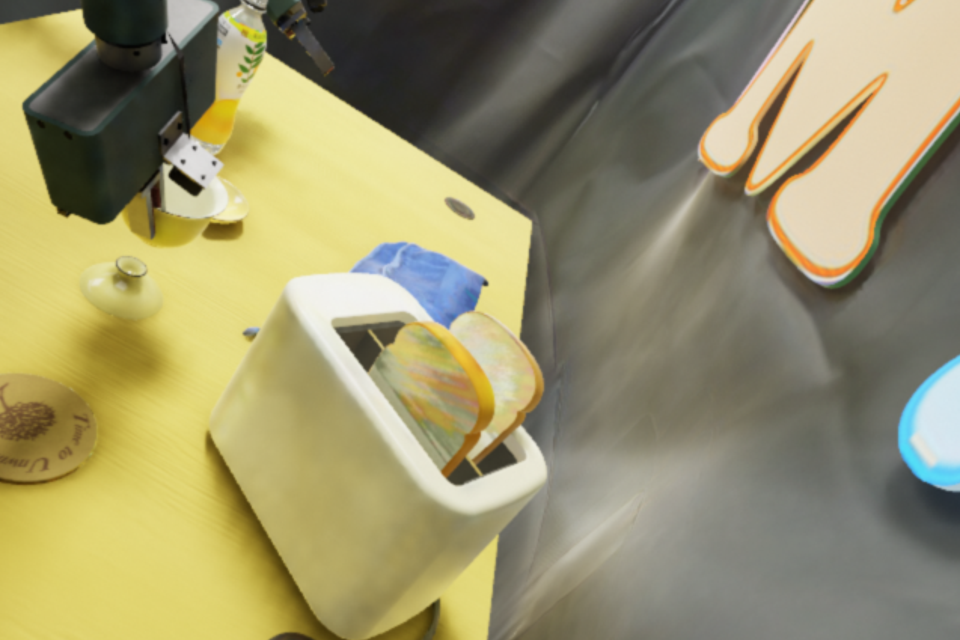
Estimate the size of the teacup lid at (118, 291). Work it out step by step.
Real size ≈ 6.7 cm
Endpoints: (88, 301), (155, 280)
Apparent size = √((155 − 88)² + (301 − 280)²) = 70 px
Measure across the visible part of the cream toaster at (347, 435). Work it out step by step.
Real size ≈ 21.9 cm
Endpoints: (259, 330), (462, 573)
Apparent size = √((462 − 259)² + (573 − 330)²) = 317 px
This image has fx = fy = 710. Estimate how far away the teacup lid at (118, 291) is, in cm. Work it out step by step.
Distance = focal length × real size ÷ apparent size = 710 × 6.7 ÷ 70 = 68.0 cm
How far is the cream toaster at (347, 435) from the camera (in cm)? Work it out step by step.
Distance = focal length × real size ÷ apparent size = 710 × 21.9 ÷ 317 = 49.1 cm
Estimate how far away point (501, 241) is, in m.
1.190
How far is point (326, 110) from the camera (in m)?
1.230
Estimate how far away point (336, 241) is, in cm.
91.5
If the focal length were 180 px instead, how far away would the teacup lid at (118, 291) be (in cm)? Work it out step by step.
Distance = focal length × real size ÷ apparent size = 180 × 6.7 ÷ 70 = 17.2 cm
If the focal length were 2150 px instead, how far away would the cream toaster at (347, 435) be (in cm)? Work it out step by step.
Distance = focal length × real size ÷ apparent size = 2150 × 21.9 ÷ 317 = 148.5 cm
